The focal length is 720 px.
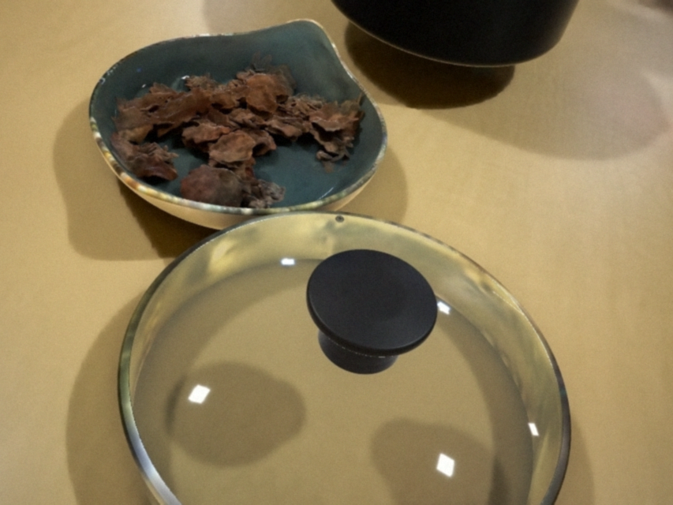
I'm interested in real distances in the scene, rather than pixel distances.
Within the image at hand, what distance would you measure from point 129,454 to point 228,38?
1.001 ft

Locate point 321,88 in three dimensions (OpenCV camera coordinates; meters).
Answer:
(-0.011, -0.115, 0.505)

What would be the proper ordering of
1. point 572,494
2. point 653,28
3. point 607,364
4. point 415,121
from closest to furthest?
point 572,494 < point 607,364 < point 415,121 < point 653,28

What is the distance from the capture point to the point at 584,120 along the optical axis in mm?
572

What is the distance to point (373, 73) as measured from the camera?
0.567 meters

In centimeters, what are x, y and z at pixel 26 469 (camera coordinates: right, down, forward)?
(-13.1, 9.2, 30.4)

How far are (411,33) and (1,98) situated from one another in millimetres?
278

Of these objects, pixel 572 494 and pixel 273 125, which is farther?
pixel 273 125

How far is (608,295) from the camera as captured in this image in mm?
438

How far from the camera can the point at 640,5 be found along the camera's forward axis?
0.744 meters

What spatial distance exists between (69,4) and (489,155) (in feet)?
1.137

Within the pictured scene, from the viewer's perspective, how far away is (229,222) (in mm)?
392

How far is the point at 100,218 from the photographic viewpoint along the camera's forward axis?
1.349 ft

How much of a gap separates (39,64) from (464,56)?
29.8 cm

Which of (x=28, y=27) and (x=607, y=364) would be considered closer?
(x=607, y=364)

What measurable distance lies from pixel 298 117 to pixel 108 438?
246 millimetres

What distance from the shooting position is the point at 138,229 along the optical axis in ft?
1.346

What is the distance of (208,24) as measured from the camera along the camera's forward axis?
0.578 metres

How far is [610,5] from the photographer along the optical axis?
73.1 centimetres

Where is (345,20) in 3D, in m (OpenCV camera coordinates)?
(0.007, -0.199, 0.619)

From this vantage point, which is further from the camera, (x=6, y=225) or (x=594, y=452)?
(x=6, y=225)

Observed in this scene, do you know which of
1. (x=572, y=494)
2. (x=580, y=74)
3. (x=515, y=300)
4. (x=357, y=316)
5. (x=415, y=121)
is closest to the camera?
(x=357, y=316)

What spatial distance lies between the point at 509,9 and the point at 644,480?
0.305 meters
